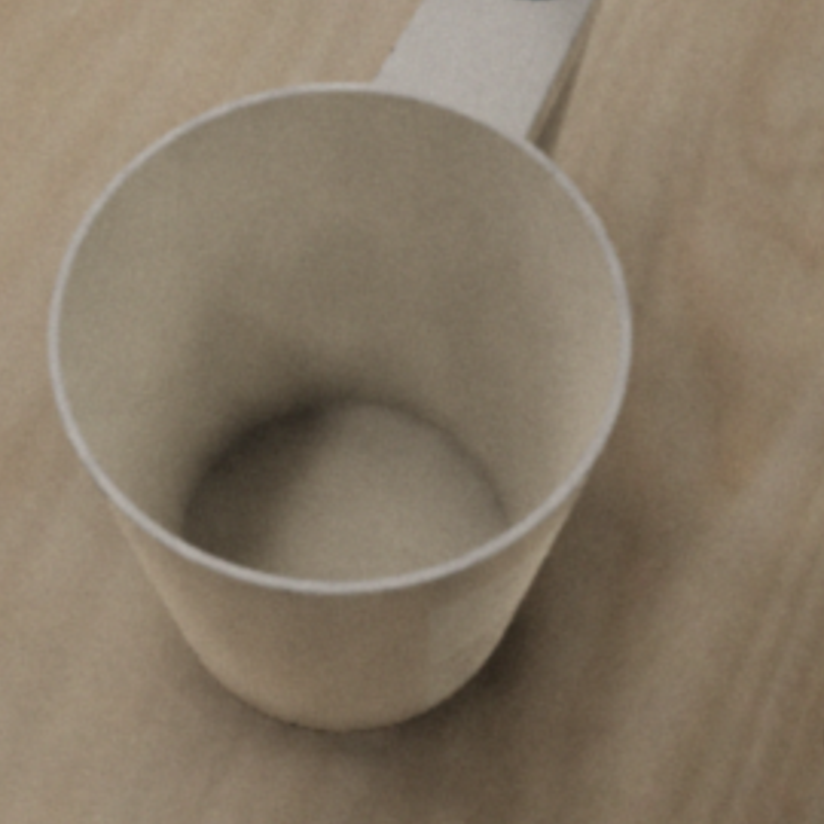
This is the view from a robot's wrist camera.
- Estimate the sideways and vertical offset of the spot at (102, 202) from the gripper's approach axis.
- 1.1 inches left; 0.7 inches up.
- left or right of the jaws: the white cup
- Right.
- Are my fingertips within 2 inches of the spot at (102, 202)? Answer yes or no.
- No.
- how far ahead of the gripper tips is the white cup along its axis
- 4.6 inches.
